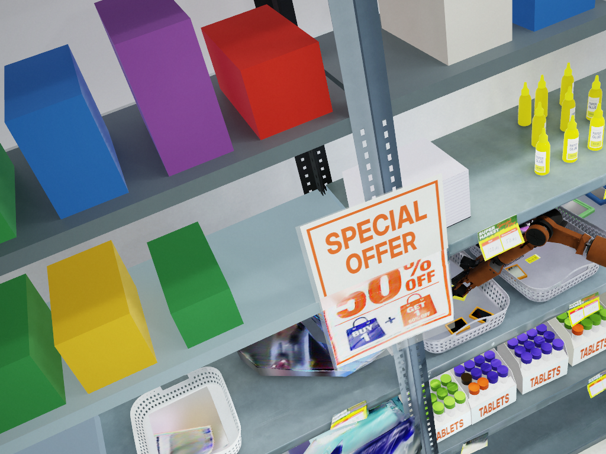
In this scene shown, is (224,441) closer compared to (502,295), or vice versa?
(224,441)

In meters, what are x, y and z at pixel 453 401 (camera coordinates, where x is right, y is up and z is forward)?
(0.427, -0.496, 1.752)

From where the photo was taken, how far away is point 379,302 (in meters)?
1.34

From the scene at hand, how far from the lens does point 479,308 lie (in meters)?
1.66

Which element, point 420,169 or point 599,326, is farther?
point 599,326

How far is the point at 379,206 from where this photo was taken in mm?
1193

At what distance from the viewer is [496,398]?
71.27 inches

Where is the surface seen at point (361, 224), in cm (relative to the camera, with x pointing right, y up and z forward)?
(11.5, 0.4, 120.5)

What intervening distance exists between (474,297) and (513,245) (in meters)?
0.36

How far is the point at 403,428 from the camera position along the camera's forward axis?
161.4cm

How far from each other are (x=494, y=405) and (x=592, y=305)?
1.365 feet

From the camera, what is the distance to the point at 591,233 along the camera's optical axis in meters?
1.77

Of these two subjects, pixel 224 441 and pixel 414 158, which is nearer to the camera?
pixel 414 158

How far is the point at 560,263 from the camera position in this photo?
1740mm

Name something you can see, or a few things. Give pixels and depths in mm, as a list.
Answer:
- small price card (351, 418): 1524 mm
- white offer poster (371, 302): 1334 mm

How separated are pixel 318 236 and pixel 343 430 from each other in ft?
2.03

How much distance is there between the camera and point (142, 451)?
151.3cm

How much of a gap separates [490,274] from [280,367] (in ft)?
1.94
